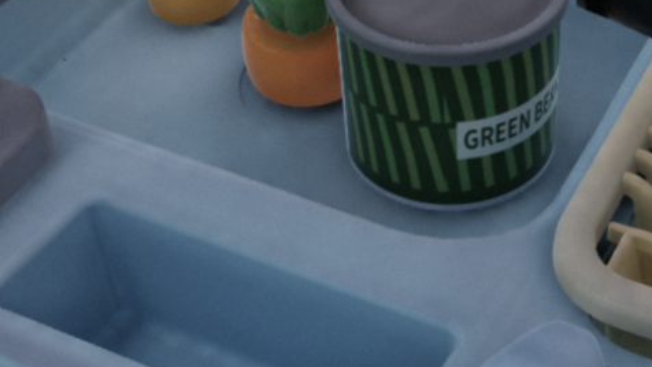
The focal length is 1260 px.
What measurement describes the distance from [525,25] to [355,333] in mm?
102

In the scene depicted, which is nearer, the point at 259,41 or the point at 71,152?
the point at 71,152

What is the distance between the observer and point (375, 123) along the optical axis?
0.340 metres

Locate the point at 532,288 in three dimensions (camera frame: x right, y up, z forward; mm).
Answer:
(42, -21, 257)

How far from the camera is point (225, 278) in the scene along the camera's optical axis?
282 mm

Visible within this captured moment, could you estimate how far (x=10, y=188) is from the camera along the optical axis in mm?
288

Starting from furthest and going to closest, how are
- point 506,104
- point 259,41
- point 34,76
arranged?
point 34,76, point 259,41, point 506,104

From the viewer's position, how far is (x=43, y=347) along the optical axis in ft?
0.842

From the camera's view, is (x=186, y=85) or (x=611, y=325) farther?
(x=186, y=85)

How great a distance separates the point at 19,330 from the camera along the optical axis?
0.854 ft

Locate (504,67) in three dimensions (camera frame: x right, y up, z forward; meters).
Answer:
(0.046, 0.029, 0.319)

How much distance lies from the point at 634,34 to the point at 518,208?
8.9 centimetres

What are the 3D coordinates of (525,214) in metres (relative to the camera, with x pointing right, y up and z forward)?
(0.055, -0.009, 0.349)

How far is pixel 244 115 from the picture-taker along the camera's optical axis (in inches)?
15.35

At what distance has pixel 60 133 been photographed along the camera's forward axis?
30.4 centimetres

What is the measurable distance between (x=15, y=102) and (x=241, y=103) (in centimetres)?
10.7

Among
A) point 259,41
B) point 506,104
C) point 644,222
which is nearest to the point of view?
point 644,222

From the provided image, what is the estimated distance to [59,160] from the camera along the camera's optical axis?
11.71 inches

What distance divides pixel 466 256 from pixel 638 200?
0.131ft

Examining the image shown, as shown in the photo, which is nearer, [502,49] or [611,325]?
[611,325]

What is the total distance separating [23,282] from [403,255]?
83 millimetres

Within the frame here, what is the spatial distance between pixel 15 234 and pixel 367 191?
114 mm

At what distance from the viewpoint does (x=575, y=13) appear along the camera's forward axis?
16.29 inches
